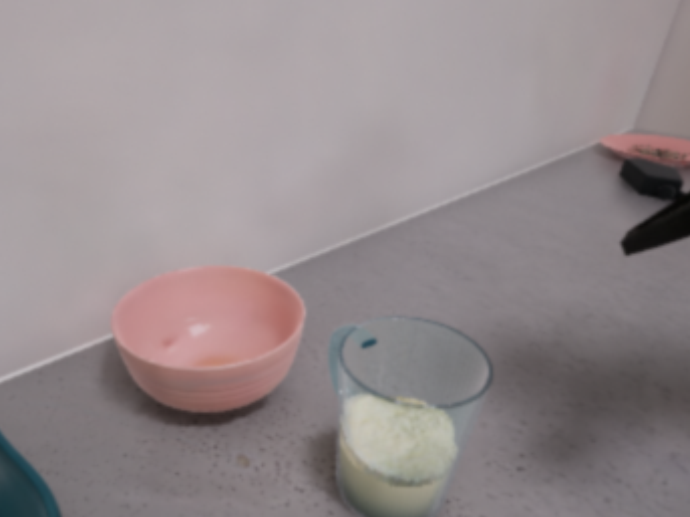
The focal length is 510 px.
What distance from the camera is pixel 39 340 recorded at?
0.398 meters

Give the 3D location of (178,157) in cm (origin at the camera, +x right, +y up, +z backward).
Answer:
(-15.3, 8.8, -45.0)

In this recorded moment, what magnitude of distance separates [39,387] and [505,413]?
0.378m

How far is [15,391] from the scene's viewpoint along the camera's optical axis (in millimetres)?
372

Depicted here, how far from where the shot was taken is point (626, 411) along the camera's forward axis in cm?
42.8

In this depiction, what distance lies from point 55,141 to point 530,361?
17.12 inches

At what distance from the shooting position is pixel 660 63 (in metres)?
1.362

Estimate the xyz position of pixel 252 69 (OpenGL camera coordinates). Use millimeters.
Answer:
(-91, 171, -483)

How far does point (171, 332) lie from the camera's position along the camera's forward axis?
42.9 cm

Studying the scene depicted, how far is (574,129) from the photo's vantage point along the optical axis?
3.674 feet

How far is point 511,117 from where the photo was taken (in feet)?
2.963

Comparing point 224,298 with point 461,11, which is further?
point 461,11

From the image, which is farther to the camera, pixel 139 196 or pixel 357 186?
pixel 357 186

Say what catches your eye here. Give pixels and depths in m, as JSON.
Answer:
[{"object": "pink bowl", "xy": [242, 318], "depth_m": 0.451}, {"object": "clear cup", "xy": [407, 477], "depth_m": 0.276}, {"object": "black charger", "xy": [660, 186], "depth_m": 0.904}]

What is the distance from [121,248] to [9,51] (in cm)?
17.0

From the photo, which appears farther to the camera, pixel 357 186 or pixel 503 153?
pixel 503 153

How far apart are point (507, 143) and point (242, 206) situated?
1.835 feet

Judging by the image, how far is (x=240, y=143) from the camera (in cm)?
49.9
